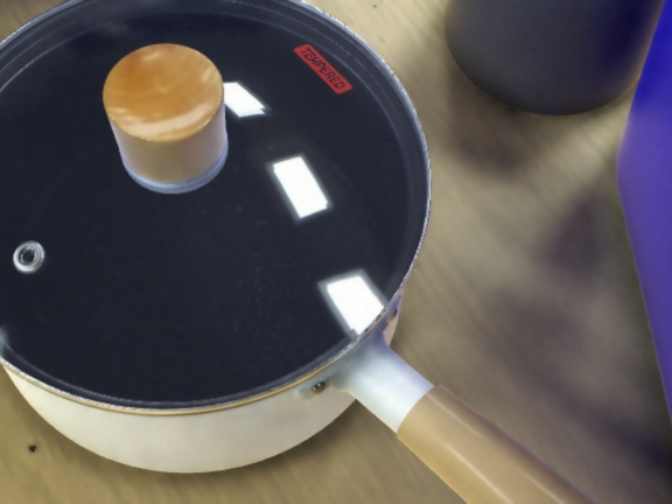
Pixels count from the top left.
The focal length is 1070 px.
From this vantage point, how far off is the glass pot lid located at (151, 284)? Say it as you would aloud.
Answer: three hundred twenty-nine millimetres
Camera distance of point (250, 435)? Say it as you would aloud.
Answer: three hundred sixty-three millimetres
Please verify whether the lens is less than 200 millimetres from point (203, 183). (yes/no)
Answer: no
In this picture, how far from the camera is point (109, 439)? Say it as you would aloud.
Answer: three hundred sixty-five millimetres
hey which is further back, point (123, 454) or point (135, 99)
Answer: point (123, 454)
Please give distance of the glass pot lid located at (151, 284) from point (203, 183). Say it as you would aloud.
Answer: thirty-six millimetres
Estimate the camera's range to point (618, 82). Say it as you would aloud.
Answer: four hundred sixty-seven millimetres
